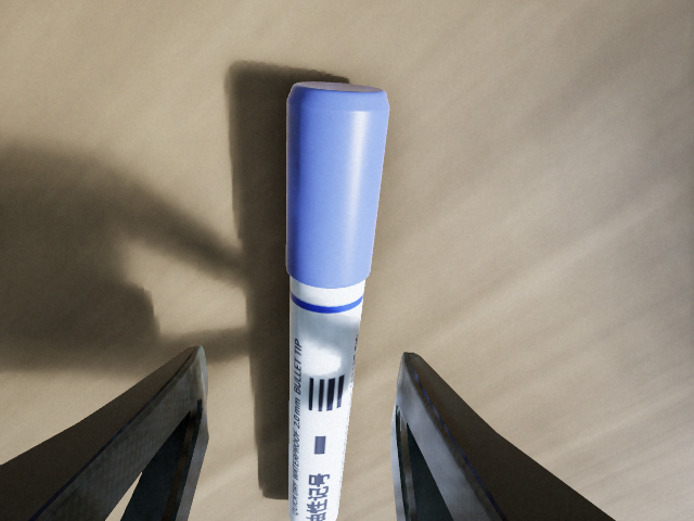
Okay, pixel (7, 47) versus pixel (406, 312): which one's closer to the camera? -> Pixel (7, 47)
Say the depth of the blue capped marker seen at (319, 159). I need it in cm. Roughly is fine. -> 8cm
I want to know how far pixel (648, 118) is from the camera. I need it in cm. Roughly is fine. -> 9cm
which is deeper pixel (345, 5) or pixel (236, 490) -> Pixel (236, 490)
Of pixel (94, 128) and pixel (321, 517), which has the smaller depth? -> Pixel (94, 128)
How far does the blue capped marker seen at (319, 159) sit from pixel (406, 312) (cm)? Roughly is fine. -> 6cm
